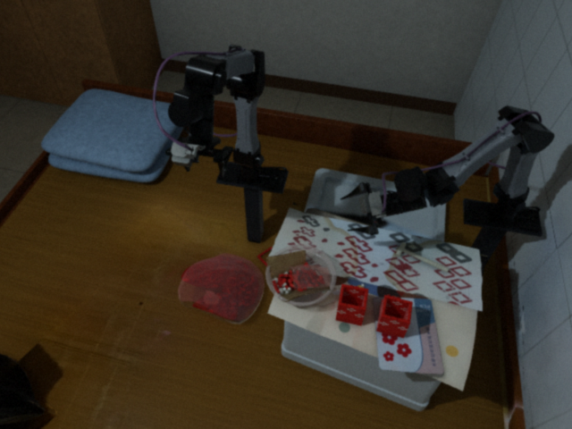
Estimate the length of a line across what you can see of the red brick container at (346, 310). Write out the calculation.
True size ≈ 6.9 cm
Edges: (338, 302), (366, 307)
Size in pixels = √((366 − 338)² + (307 − 302)²) = 28 px
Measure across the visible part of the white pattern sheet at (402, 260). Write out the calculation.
True size ≈ 59.9 cm
Edges: (278, 231), (482, 280)
Size in pixels = √((482 − 278)² + (280 − 231)²) = 210 px
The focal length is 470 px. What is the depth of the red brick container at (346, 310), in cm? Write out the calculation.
Depth = focal length × true size ÷ size in pixels = 470 × 6.9 ÷ 28 = 115.8 cm
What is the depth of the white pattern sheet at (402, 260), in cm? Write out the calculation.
Depth = focal length × true size ÷ size in pixels = 470 × 59.9 ÷ 210 = 134.1 cm
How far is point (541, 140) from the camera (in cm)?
112.7
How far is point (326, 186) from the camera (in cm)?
199.8
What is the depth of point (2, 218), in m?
1.928
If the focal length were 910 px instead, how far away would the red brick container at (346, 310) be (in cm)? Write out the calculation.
Depth = focal length × true size ÷ size in pixels = 910 × 6.9 ÷ 28 = 224.2 cm
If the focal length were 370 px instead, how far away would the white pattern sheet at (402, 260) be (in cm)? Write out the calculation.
Depth = focal length × true size ÷ size in pixels = 370 × 59.9 ÷ 210 = 105.5 cm
